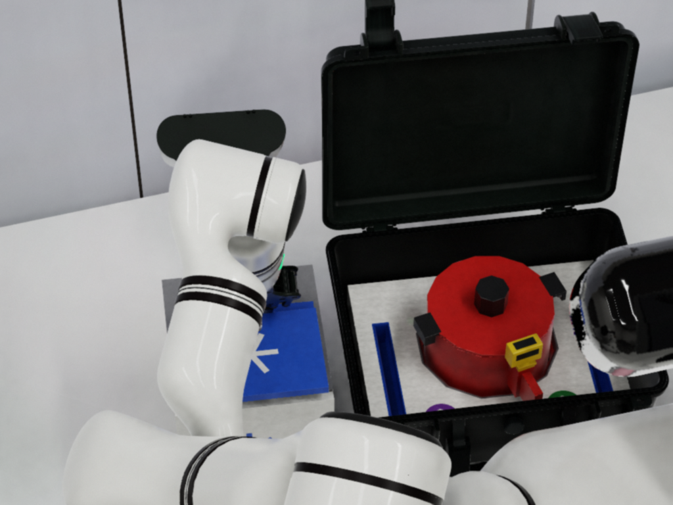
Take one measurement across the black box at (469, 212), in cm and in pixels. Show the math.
True size: about 28.2 cm
Endpoints: (322, 204), (621, 222)
Size in pixels = sqrt((621 - 322)^2 + (222 - 204)^2) = 300 px
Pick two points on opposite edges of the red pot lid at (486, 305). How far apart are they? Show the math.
True size: about 11.5 cm
Endpoints: (427, 294), (553, 318)
Size in pixels = sqrt((553 - 427)^2 + (318 - 294)^2) = 128 px
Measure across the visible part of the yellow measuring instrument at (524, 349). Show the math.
True size: about 3.7 cm
Endpoints: (504, 356), (542, 344)
Size in pixels = sqrt((542 - 504)^2 + (356 - 344)^2) = 40 px
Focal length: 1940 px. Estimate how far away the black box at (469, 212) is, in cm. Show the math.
Depth = focal length * true size / size in pixels = 1940 * 28.2 / 300 = 182.4 cm
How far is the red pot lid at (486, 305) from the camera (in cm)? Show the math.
Depth = focal length * true size / size in pixels = 1940 * 11.5 / 128 = 174.3 cm
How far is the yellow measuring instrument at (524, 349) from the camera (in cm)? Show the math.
Depth = focal length * true size / size in pixels = 1940 * 3.7 / 40 = 179.4 cm
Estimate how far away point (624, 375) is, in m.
1.088
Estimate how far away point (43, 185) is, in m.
1.928
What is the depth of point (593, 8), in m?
1.958
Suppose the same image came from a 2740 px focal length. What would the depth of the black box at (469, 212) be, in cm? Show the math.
Depth = focal length * true size / size in pixels = 2740 * 28.2 / 300 = 257.6 cm
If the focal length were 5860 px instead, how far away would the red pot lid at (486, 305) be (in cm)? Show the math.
Depth = focal length * true size / size in pixels = 5860 * 11.5 / 128 = 526.5 cm
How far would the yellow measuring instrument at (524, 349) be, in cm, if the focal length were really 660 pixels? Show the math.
Depth = focal length * true size / size in pixels = 660 * 3.7 / 40 = 61.0 cm
